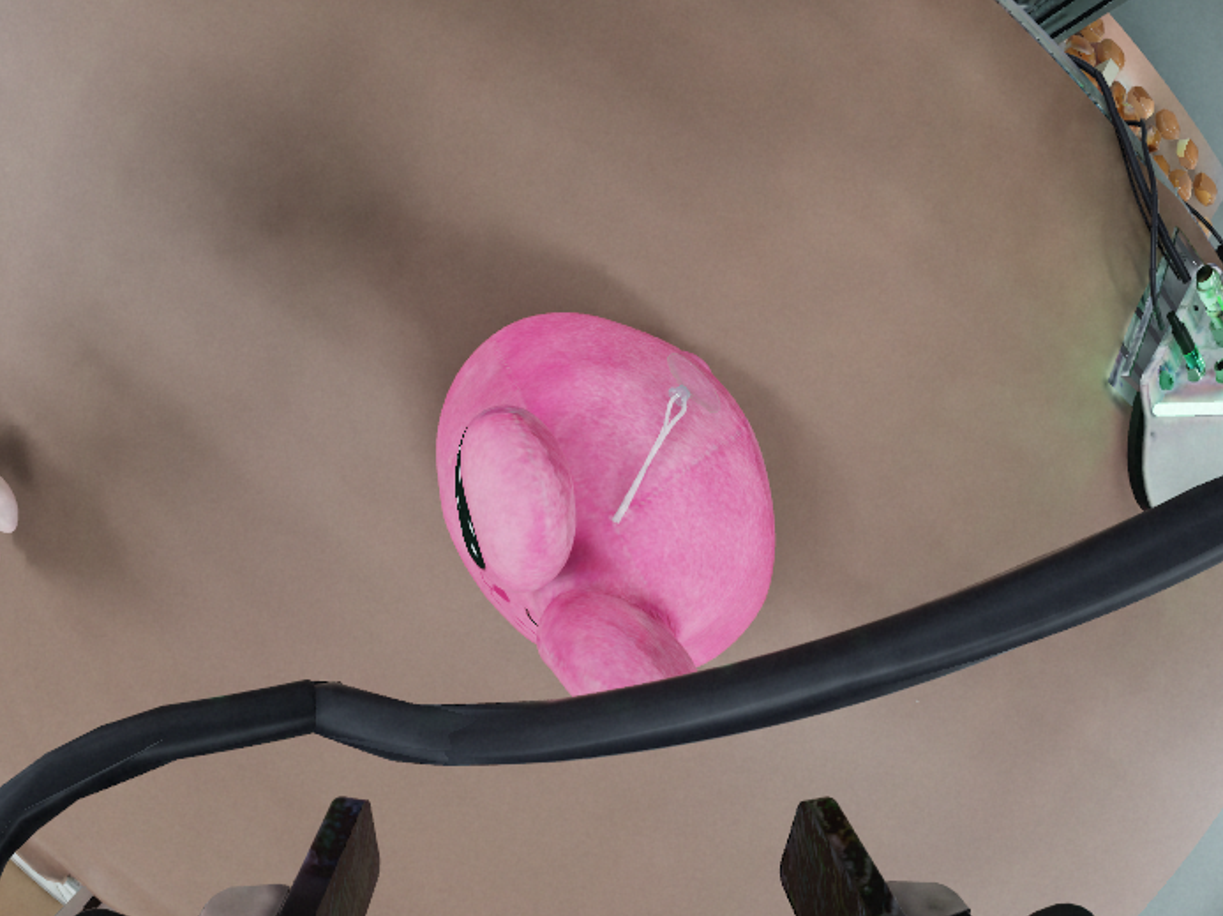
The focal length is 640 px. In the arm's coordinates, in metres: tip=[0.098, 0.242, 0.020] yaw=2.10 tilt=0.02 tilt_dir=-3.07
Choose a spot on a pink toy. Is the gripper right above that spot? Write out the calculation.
Pink toy: pixel (641, 514)
Going straight down, the gripper lands at: (571, 668)
Error right in the image ~ 0.027 m
Error up in the image ~ 0.035 m
Image right, in the arm's axes = (cos(yaw), sin(yaw)) = (cos(2.10), sin(2.10)) = (-0.505, 0.863)
Image up, in the arm's axes = (-sin(yaw), cos(yaw)) = (-0.863, -0.505)
Move = error right * image right + error up * image up = 0.027 * (-0.505, 0.863) + 0.035 * (-0.863, -0.505) = (-0.044, 0.006) m
Target = tip + move = (0.098, 0.242) + (-0.044, 0.006) = (0.054, 0.248) m
Distance to move = sqrt((-0.044)**2 + 0.006**2) = 0.044 m
Lined up (within 0.02 m)? 0.044 >= 0.02, so no
